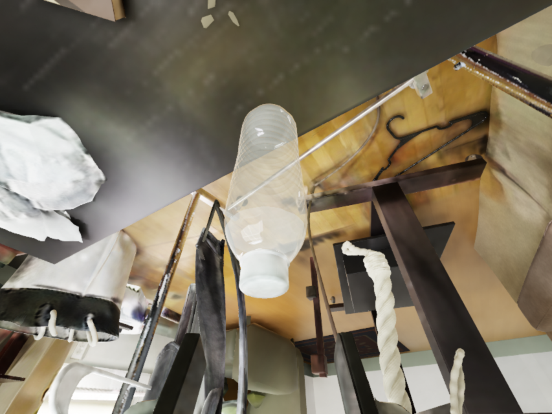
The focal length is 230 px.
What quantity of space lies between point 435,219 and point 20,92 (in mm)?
1336

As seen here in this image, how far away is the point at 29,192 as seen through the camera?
12.67 inches

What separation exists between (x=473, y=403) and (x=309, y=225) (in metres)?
0.530

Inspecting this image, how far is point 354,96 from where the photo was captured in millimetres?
248

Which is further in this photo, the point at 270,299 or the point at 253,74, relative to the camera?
the point at 270,299

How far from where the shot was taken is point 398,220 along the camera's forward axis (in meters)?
0.700

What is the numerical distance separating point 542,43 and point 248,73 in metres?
0.648

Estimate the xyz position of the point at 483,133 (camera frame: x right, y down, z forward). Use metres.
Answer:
(0.692, -0.245, 0.771)

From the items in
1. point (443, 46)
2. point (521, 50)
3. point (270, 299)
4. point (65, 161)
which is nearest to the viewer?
point (443, 46)

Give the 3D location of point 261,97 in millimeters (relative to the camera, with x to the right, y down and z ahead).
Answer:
(-15, -117, 249)

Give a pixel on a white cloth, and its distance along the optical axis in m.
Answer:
[24, 166], 0.284 m

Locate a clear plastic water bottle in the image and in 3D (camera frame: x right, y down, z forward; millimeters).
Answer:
(268,152), at (-6, -43, 183)

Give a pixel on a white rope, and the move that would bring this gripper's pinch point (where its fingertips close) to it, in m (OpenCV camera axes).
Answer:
(389, 372), offset (0.069, 0.036, 0.023)

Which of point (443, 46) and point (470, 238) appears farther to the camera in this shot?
point (470, 238)

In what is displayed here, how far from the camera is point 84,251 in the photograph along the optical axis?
1.021m

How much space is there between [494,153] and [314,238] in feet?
2.486

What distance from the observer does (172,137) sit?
0.930 feet

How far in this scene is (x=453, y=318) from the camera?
0.503 metres

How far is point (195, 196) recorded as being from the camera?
0.779m

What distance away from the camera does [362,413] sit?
0.076 meters
